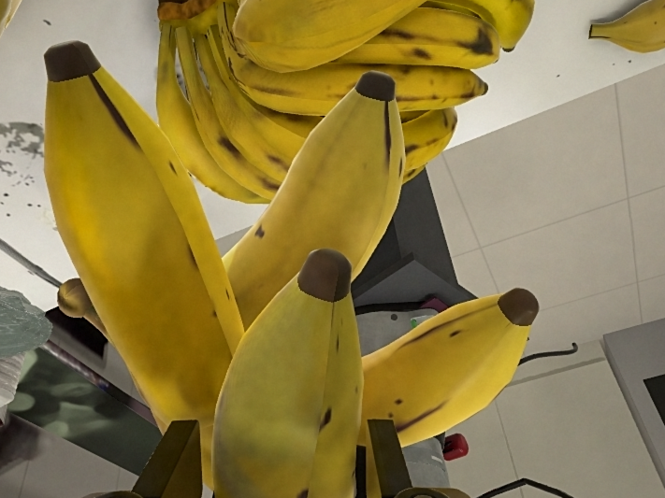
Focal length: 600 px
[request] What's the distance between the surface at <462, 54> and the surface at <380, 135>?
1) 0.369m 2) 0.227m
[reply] 2) 0.227m
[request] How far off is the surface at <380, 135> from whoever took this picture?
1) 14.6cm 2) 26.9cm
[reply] 1) 14.6cm
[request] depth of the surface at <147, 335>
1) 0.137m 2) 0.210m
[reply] 1) 0.137m
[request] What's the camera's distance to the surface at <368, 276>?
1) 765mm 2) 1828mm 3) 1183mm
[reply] 1) 765mm
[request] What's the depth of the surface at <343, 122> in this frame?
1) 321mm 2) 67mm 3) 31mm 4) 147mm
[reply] 4) 147mm
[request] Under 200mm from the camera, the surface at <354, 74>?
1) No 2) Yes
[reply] 1) No
